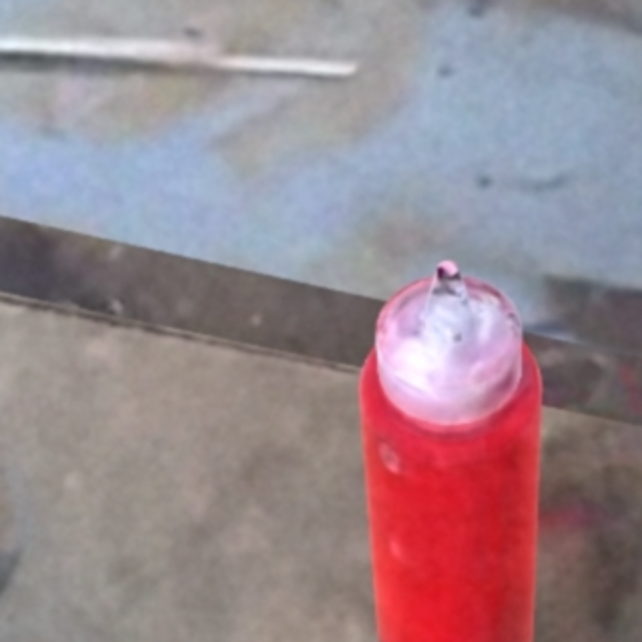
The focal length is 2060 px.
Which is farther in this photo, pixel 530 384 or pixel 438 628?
pixel 438 628

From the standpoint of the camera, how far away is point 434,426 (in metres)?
0.621

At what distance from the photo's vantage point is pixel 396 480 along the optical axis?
642 millimetres

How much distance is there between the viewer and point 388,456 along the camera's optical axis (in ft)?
2.084

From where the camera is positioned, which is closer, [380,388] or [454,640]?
[380,388]

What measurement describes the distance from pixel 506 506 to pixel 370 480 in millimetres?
45

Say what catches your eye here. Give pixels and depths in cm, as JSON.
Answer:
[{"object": "red glue bottle", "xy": [454, 508], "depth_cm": 64.3}]

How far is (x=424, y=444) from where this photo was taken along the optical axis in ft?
2.039

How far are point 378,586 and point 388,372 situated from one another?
12.4 centimetres

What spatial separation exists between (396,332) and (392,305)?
0.011 m

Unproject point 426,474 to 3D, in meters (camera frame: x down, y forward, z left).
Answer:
(0.047, 0.631, -0.032)

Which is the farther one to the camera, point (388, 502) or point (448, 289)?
point (388, 502)

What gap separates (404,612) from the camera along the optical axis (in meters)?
0.704

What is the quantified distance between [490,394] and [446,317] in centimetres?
2.8

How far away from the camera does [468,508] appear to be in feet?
2.111

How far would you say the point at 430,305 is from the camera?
0.606m

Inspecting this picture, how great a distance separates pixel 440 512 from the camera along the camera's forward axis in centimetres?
64.5

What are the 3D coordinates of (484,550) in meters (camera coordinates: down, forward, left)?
(0.074, 0.665, -0.053)
